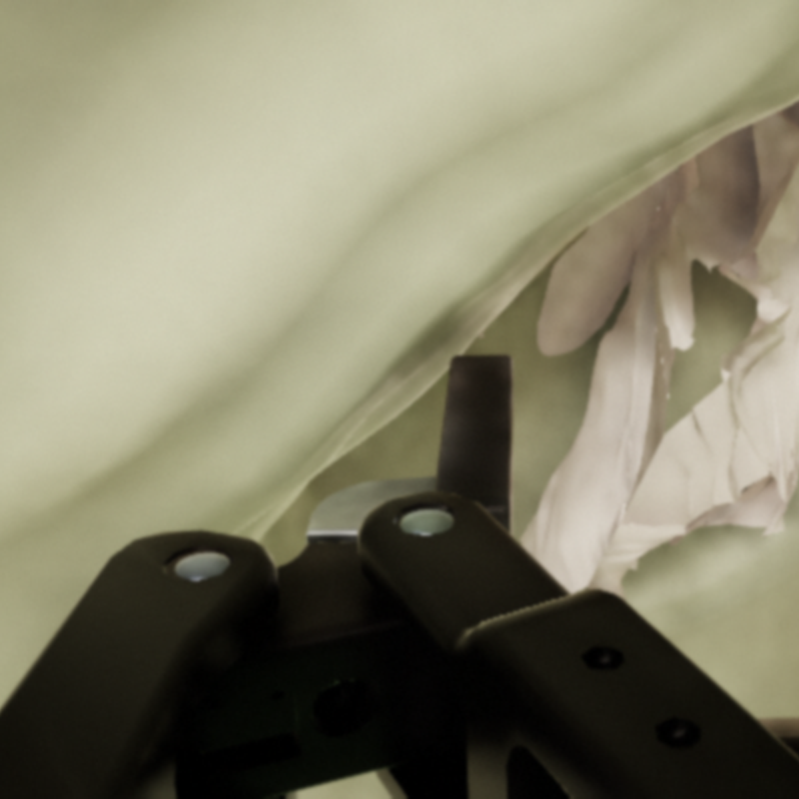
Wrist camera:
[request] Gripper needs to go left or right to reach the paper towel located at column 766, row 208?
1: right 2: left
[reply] 1
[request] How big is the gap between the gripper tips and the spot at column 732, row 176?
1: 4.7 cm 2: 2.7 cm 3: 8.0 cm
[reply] 3
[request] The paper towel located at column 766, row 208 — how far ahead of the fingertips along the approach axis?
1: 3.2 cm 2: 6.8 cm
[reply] 2
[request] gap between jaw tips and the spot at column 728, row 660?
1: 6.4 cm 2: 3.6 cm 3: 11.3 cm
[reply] 3
